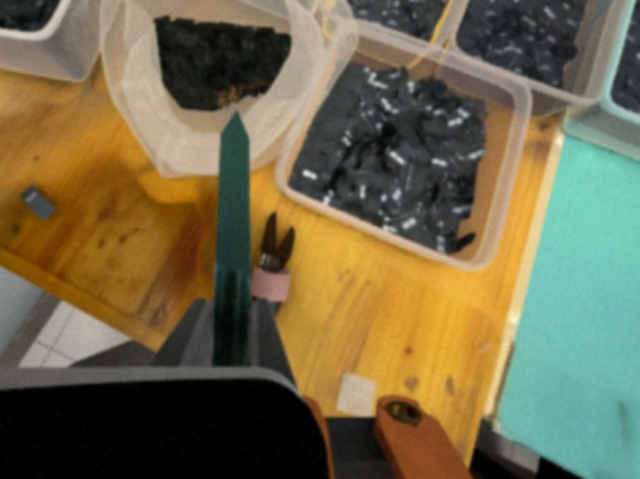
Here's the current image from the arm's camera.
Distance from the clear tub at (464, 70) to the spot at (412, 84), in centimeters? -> About 3.9 cm.
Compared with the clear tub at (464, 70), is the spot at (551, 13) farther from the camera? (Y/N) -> Y.
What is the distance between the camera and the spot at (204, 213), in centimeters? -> About 26.1 cm.
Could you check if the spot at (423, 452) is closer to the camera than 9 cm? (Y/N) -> Y.
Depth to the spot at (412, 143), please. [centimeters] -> About 28.9 cm.
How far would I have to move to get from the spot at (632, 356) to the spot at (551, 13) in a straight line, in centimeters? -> About 29.2 cm.
